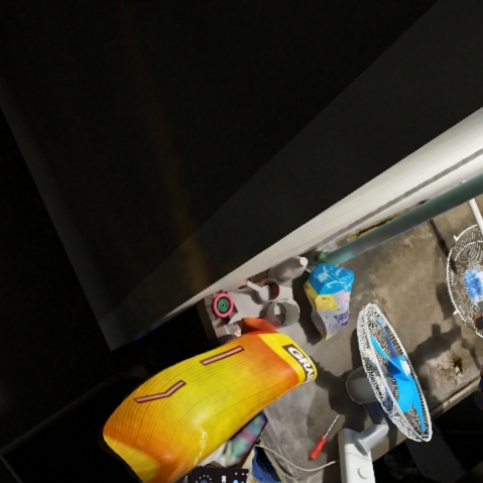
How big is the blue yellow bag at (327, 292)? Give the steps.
Real size ≈ 21.7 cm
Opposite edges: (321, 336), (331, 264)
Apparent size = sqrt((331 - 321)^2 + (336 - 264)^2) = 73 px
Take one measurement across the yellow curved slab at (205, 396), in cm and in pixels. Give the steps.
Real size ≈ 51.2 cm
Opposite edges: (119, 460), (288, 336)
Apparent size = sqrt((288 - 119)^2 + (460 - 336)^2) = 210 px
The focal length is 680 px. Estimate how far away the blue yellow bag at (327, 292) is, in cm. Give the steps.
Distance = focal length * real size / apparent size = 680 * 21.7 / 73 = 202.1 cm
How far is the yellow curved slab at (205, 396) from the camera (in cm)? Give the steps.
Distance = focal length * real size / apparent size = 680 * 51.2 / 210 = 165.8 cm
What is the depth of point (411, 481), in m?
3.131
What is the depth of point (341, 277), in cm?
198.6
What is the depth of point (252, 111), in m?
1.123
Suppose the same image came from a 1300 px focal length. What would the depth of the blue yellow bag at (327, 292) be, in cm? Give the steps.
Distance = focal length * real size / apparent size = 1300 * 21.7 / 73 = 386.4 cm
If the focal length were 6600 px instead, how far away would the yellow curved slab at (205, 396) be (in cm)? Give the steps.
Distance = focal length * real size / apparent size = 6600 * 51.2 / 210 = 1609.1 cm
